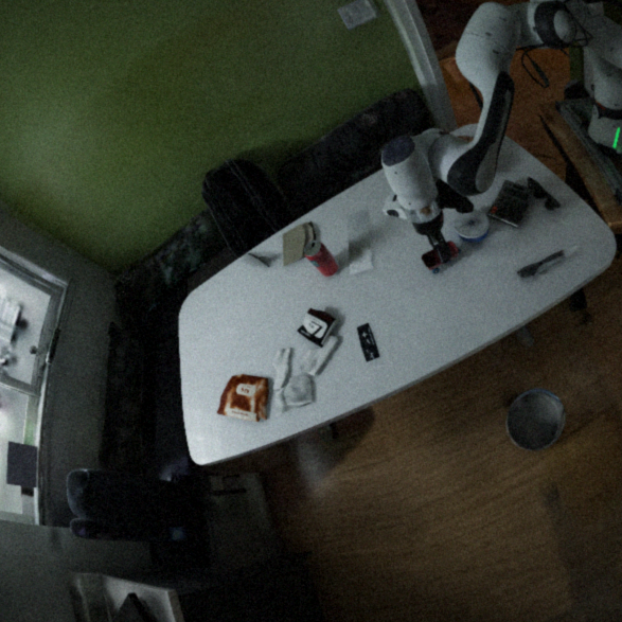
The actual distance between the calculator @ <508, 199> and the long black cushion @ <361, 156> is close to 86.3 cm.
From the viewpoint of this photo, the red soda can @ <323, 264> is 95.0 cm away.
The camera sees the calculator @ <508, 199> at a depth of 77.6 cm.
